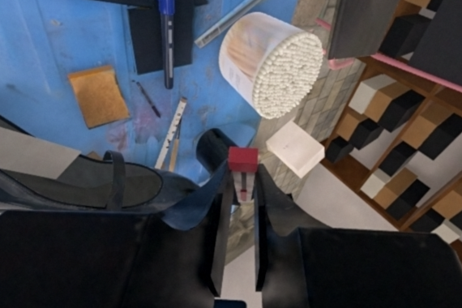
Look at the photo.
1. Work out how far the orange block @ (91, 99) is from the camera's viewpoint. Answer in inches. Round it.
9 in.
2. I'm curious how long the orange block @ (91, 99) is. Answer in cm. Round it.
5 cm.
